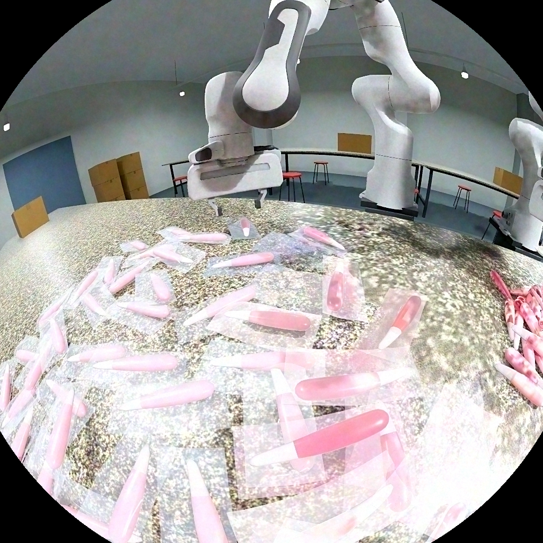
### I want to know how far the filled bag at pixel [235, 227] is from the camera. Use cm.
43.4 cm from the camera.

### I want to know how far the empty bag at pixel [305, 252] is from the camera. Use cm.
33.4 cm from the camera.

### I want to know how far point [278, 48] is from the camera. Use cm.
19.0 cm from the camera.

